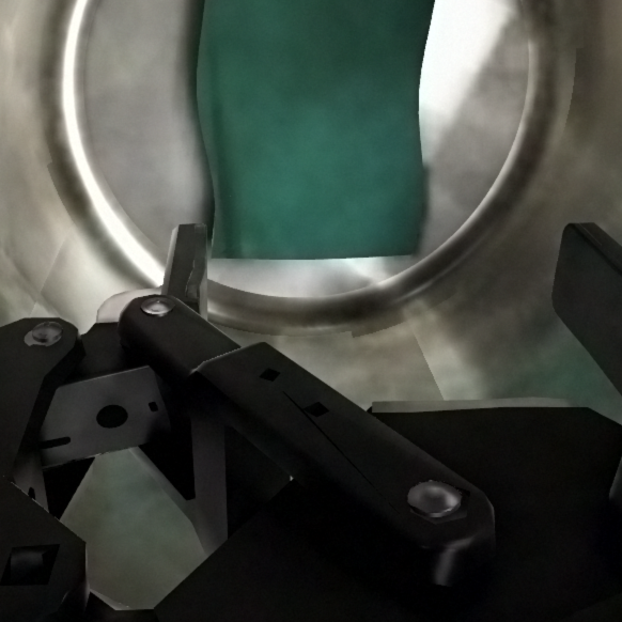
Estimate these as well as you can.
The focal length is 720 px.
**Question:** From the camera, how far is the green sponge @ (305, 153) in mm? Tell me briefly.
**Answer:** Close to 233 mm.

**Question:** For the log: distance between the green sponge @ (305, 153) and point (421, 230) in mm? Tell me briefly.
**Answer:** Straight line: 57 mm.

**Question:** Would you say point (421, 230) is behind point (106, 53), depth-wise, from the camera's view? (Y/N)
**Answer:** Y.

**Question:** Is the camera closer to point (340, 249) than to point (439, 565)? (Y/N)
**Answer:** N.

